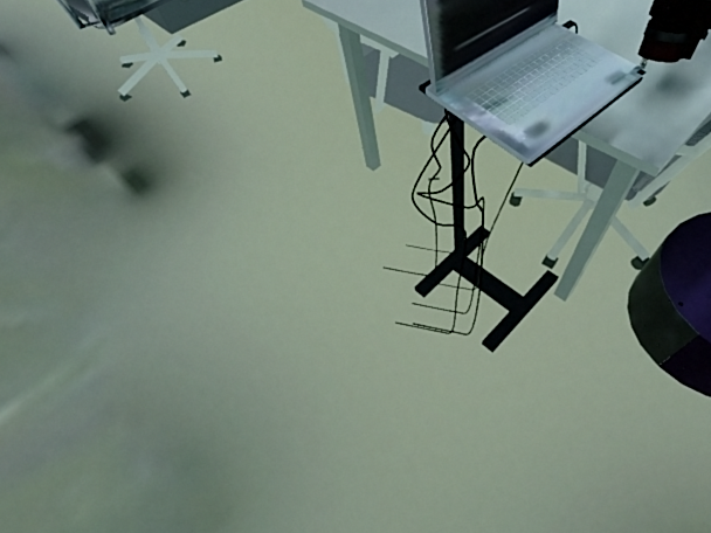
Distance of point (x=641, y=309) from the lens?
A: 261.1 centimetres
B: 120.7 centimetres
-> B: 120.7 centimetres
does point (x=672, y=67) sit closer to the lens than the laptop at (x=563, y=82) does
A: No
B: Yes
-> A: No
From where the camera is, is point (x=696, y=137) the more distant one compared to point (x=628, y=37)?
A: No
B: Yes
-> A: No
